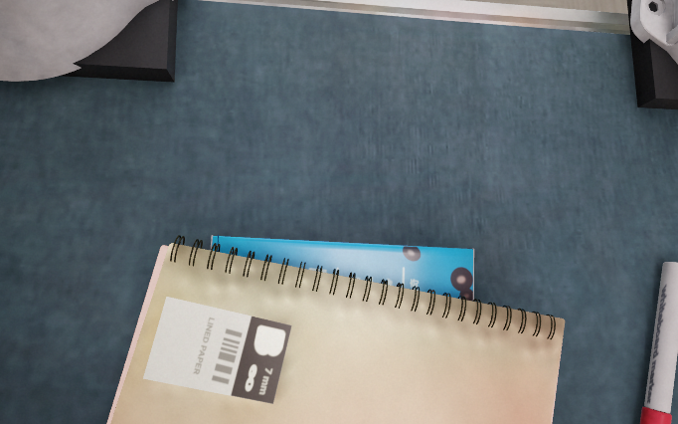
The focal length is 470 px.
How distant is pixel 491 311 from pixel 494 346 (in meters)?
0.018

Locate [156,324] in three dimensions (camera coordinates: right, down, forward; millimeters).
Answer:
(-83, 53, 224)

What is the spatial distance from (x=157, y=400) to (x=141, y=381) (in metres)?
0.011

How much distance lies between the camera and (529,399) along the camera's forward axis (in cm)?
23.4

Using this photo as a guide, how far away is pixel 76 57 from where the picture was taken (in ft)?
0.920

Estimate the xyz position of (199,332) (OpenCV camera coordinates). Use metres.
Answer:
(-0.064, 0.057, 0.225)

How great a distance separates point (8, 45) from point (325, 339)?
222mm

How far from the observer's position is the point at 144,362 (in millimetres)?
221

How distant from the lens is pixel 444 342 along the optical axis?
234 mm

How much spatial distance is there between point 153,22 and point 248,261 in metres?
0.162

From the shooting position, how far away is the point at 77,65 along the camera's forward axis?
0.284 metres

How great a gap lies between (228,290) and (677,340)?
0.294 m

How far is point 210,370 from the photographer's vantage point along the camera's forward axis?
223 millimetres

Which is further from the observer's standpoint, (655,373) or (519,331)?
(655,373)

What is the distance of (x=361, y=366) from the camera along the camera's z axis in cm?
22.9

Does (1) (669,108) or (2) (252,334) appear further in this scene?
(1) (669,108)

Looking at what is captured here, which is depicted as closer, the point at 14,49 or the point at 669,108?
the point at 14,49

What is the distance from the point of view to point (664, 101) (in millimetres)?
320

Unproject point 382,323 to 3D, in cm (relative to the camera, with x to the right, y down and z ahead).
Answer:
(2.3, 5.7, 23.3)

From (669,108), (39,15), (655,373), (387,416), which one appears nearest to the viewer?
(387,416)

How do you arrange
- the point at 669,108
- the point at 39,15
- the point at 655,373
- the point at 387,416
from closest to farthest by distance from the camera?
1. the point at 387,416
2. the point at 39,15
3. the point at 655,373
4. the point at 669,108

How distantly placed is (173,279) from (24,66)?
15.2 cm

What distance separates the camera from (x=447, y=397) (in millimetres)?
230
